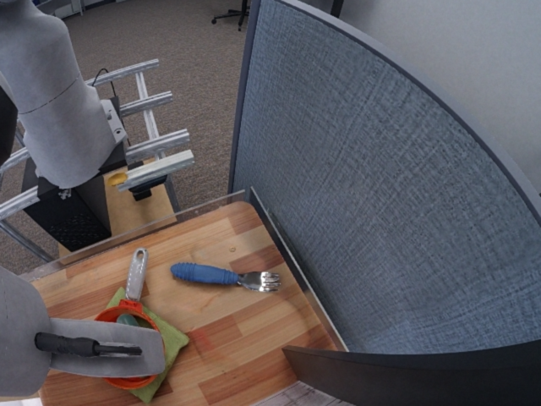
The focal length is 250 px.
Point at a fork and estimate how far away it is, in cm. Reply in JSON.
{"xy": [204, 272], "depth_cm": 27.5}
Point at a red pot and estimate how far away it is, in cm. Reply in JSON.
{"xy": [136, 261], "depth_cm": 24.8}
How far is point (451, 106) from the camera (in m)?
0.118
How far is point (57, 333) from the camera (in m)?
0.102
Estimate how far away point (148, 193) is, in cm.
72.0
